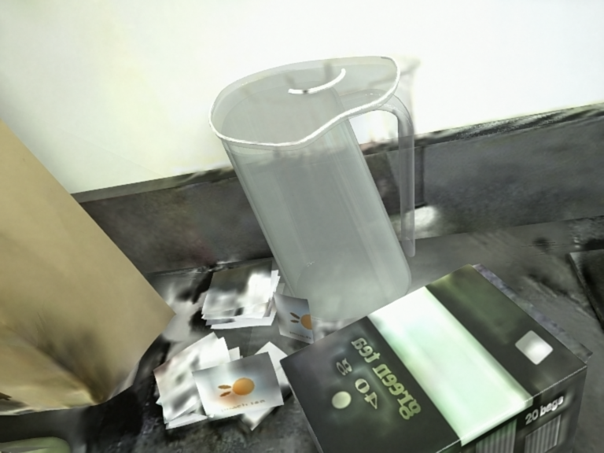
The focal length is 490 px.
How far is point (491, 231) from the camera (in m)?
0.44
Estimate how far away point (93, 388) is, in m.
0.32
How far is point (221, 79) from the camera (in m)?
0.40
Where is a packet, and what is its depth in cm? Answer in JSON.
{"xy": [251, 392], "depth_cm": 34.0}
